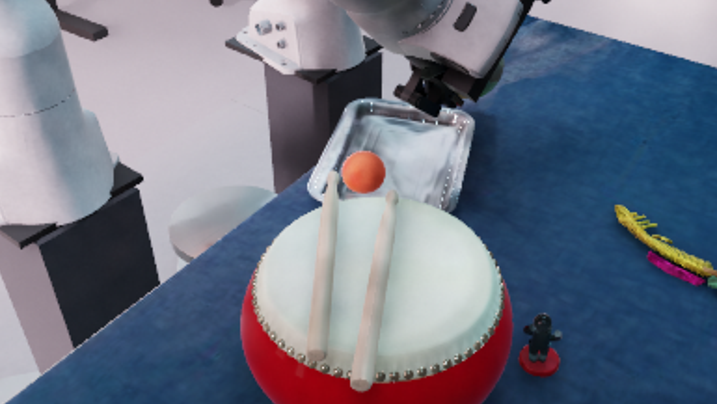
Relative to the wooden drumstick seen at (324, 298), the dark figurine seen at (535, 352) is further back by 0.111 m.
The orange ball seen at (362, 177) lies at a distance from the dark figurine seen at (535, 352) of about 0.313 m.
The orange ball seen at (362, 177) is at a depth of 0.922 m.
Of the spot at pixel (386, 241) and the spot at pixel (401, 45), the camera is farther from the spot at pixel (386, 241).
